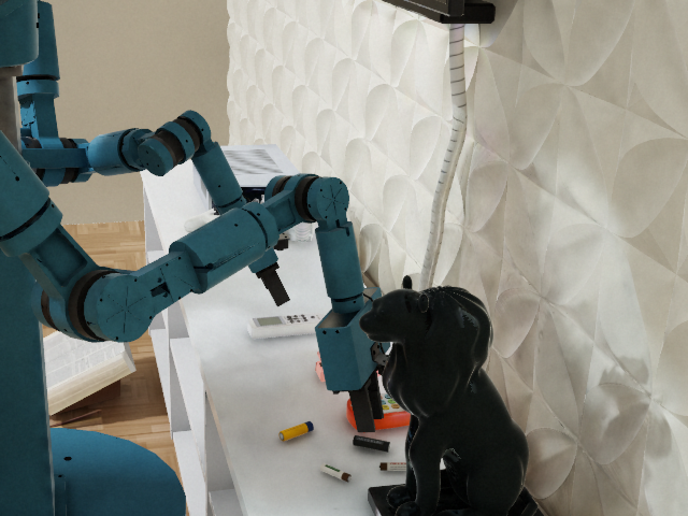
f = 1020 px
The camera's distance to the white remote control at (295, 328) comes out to 1.68 m.
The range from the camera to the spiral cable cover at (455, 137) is 1.55 m.
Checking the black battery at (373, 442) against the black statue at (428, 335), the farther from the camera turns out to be the black battery.
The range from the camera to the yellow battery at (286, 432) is 1.36 m.
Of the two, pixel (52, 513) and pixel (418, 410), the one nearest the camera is pixel (418, 410).
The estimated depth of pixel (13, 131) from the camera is 1.36 m.
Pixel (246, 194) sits 2.21 m from the camera.
